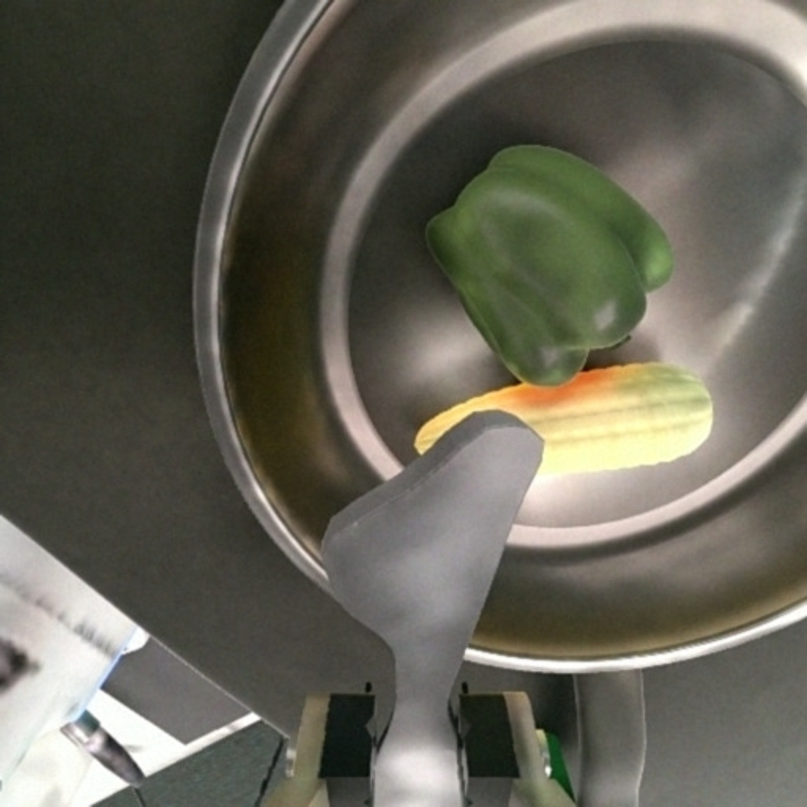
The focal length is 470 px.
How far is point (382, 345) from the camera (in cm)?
16.2
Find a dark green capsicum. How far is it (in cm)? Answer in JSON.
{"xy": [542, 290], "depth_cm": 11.1}
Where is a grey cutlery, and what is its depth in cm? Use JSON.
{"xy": [483, 467], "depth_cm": 7.1}
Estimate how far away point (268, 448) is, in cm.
14.7
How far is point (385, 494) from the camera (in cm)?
7.6
